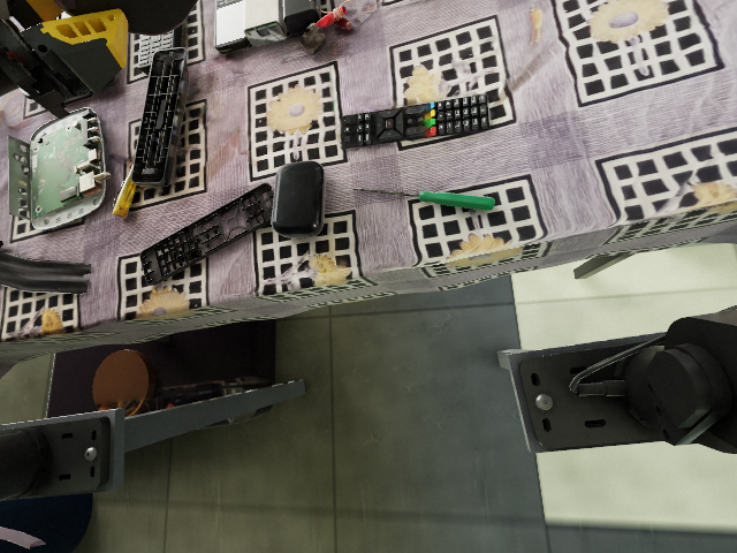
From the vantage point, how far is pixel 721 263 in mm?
907

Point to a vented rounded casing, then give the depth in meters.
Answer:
(15, 165), 0.472 meters

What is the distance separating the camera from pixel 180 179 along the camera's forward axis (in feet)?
1.448

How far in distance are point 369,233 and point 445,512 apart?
906mm

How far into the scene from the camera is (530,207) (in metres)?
0.336

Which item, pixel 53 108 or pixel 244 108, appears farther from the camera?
pixel 244 108

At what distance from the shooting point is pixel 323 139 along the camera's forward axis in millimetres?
407

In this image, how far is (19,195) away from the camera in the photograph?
0.464 metres

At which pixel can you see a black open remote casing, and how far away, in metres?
(156, 148), 0.451 metres

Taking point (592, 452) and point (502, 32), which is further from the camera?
point (592, 452)

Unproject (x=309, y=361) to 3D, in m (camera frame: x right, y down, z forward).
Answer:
(-0.188, 0.269, 1.094)

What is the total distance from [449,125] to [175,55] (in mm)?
379

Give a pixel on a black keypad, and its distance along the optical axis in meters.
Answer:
[430,115], 0.378 meters

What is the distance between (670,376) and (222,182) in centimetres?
45.1

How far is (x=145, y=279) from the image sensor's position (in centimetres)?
41.3

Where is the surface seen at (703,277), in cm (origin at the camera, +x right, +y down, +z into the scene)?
(88.3, 0.2, 90.9)

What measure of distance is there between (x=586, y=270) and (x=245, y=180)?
0.857 metres

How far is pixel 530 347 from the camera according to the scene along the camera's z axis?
965 millimetres

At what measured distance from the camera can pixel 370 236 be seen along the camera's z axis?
14.46 inches

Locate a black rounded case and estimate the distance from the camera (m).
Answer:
[308,214], 0.363 m

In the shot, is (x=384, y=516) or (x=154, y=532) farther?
(x=154, y=532)
